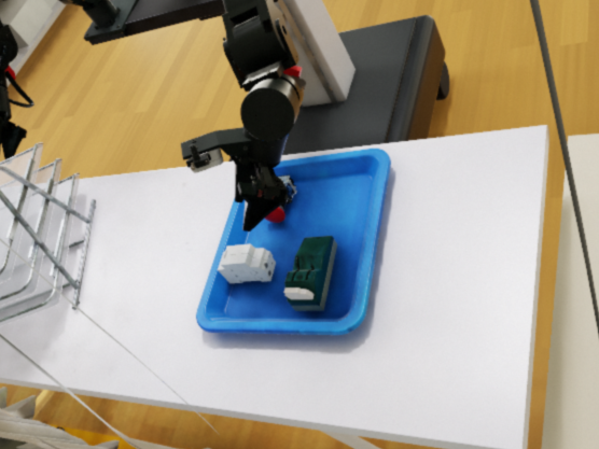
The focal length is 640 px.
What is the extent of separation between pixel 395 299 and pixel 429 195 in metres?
0.166

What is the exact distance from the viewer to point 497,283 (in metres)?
0.785

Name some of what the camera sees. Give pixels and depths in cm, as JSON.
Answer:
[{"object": "white circuit breaker", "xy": [251, 263], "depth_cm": 90.7}]

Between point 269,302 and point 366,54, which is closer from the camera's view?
point 269,302

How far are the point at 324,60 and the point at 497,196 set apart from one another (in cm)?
91.6

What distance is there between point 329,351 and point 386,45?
1232 millimetres

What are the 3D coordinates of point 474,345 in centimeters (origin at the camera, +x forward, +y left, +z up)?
(75.2, -19.6, -13.5)

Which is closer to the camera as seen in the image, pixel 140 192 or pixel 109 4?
pixel 140 192

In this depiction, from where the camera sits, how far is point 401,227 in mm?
892

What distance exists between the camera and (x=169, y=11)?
4.427ft

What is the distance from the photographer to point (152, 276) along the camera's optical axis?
104.0 cm

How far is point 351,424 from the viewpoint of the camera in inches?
29.67

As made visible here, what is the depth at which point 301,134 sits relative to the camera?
5.784ft

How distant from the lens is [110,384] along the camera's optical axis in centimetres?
93.8

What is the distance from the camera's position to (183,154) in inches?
31.48

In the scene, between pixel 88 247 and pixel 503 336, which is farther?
pixel 88 247

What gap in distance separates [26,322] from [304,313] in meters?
0.542

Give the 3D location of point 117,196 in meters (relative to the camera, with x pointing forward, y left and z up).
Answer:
(1.215, 0.350, 0.054)
